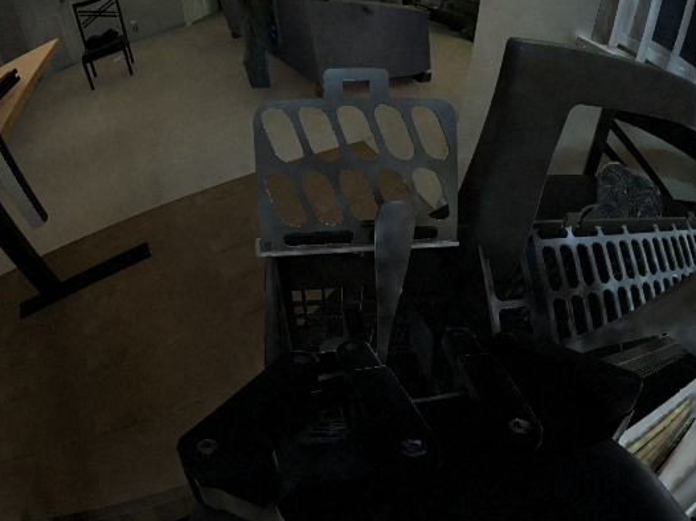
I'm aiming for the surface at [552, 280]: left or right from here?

Going by the photo, right.

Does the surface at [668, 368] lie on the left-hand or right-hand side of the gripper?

right

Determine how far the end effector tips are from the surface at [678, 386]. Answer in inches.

About 14 in from the surface at [678, 386].

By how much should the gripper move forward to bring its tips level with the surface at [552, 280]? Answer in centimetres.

I'd say 3 cm.

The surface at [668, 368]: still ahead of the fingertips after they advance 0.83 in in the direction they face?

Yes

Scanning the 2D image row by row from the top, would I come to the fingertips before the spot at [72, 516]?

Yes.

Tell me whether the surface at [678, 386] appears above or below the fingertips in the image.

The surface at [678, 386] appears below the fingertips in the image.

